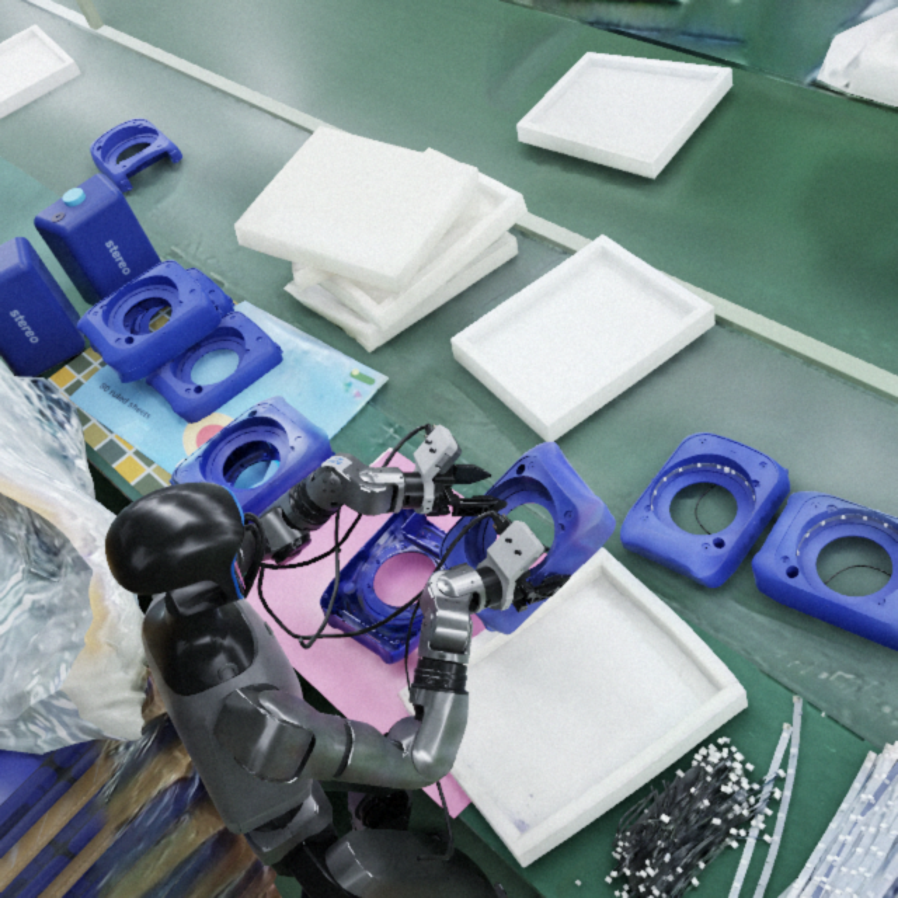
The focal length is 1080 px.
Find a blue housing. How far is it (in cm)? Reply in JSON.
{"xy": [535, 477], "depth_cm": 141.2}
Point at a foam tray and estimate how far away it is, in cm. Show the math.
Position in the image: (606, 303)
Edges: (495, 394), (663, 274)
Size in pixels = √((663 - 495)² + (394 - 274)²) = 206 px
Physical size ≈ 35.5 cm
Distance from the camera = focal length × physical size / size in pixels = 1080 × 35.5 / 206 = 186.1 cm
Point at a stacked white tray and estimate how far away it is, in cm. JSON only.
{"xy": [334, 223], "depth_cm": 191.3}
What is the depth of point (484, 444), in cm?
176.9
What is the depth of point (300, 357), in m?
1.99
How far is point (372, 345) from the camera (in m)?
1.97
